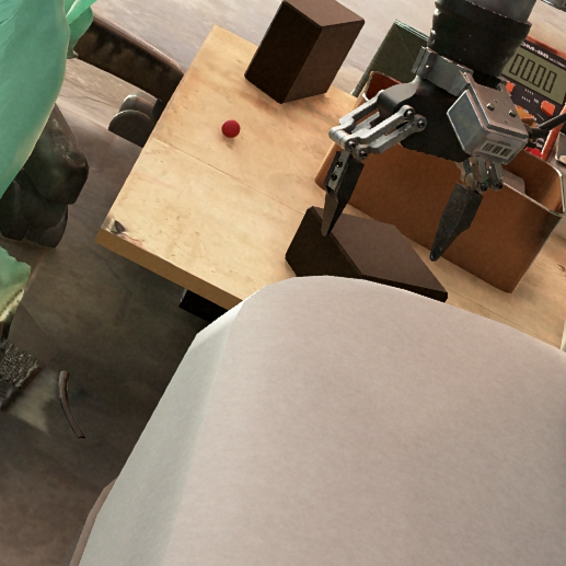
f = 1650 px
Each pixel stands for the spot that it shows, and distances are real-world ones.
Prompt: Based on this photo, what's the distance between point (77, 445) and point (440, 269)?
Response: 388 millimetres

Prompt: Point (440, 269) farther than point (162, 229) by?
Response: 183 millimetres

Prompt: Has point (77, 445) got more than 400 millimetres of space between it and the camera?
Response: yep

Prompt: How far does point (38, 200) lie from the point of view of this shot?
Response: 1279 millimetres

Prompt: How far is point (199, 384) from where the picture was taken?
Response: 775 millimetres

